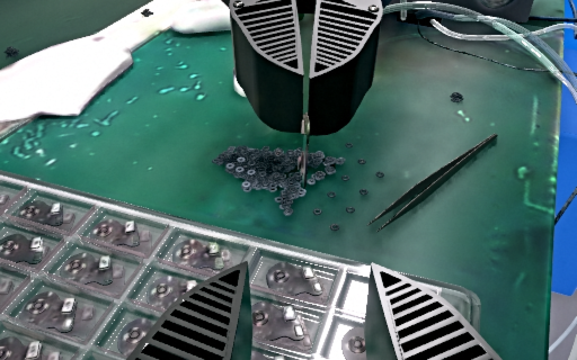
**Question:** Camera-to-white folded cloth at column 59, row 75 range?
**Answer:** 41.8cm

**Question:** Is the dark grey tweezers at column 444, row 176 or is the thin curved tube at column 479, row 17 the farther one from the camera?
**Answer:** the thin curved tube

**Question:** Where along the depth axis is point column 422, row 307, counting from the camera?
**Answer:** 10.9cm

